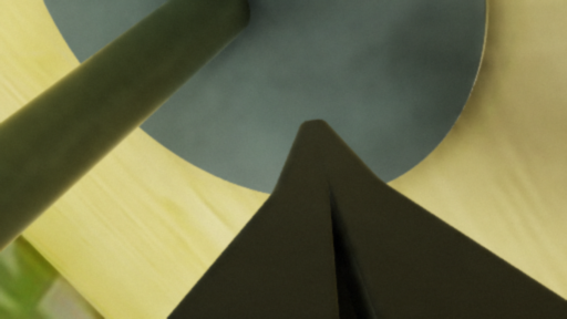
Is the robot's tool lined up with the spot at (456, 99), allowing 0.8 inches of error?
no

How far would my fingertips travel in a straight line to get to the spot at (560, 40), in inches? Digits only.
2.4

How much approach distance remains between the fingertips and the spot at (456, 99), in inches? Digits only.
1.2

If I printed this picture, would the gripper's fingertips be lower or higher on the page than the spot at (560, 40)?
lower

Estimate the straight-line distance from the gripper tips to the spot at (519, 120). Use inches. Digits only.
2.5

